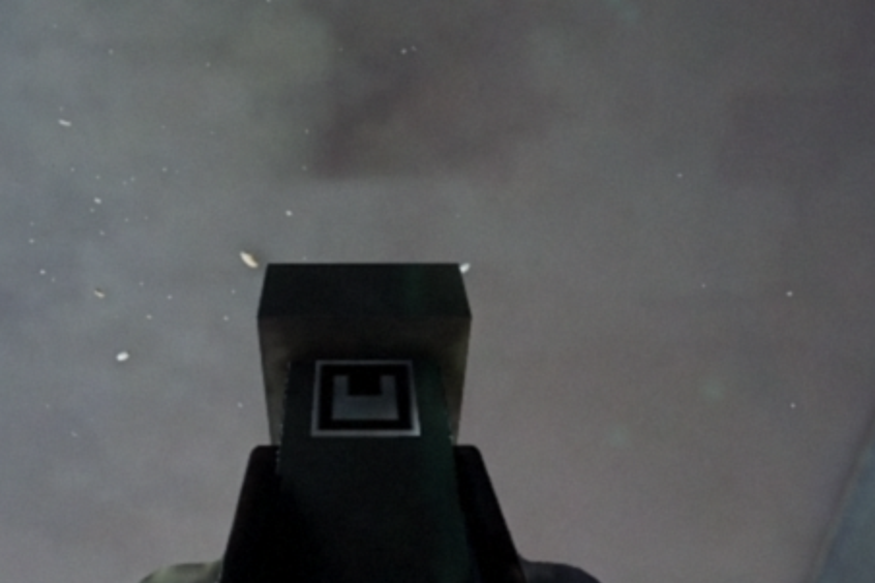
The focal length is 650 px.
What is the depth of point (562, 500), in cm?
26.5
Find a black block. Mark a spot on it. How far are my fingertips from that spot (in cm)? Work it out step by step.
Where the fingertips would meet: at (365, 481), depth ~ 12.1 cm
Black block: at (331, 419), depth ~ 11.6 cm
Forward = object depth - fingertip depth = 11.6 - 12.1 = -0.5 cm
Right of the fingertips ~ -0.6 cm
Down from the fingertips ~ -1.3 cm
Distance = sqrt(forward**2 + right**2 + down**2) = sqrt((-0.5)**2 + (-0.6)**2 + (-1.3)**2) = 1.5 cm
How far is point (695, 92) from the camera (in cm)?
17.4
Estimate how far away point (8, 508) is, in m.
0.276
